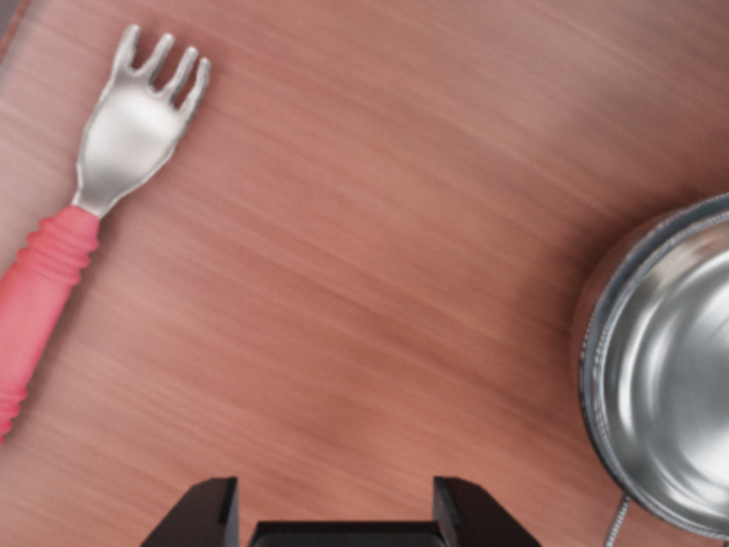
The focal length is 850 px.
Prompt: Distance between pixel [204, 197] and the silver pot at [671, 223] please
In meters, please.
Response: 0.13 meters

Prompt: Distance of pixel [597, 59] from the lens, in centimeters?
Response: 25 centimeters

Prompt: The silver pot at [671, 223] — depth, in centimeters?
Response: 23 centimeters

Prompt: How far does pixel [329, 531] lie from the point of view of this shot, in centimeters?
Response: 13 centimeters

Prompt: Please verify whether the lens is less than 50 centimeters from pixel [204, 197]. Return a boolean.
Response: True

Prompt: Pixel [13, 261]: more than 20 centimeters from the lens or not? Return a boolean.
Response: True

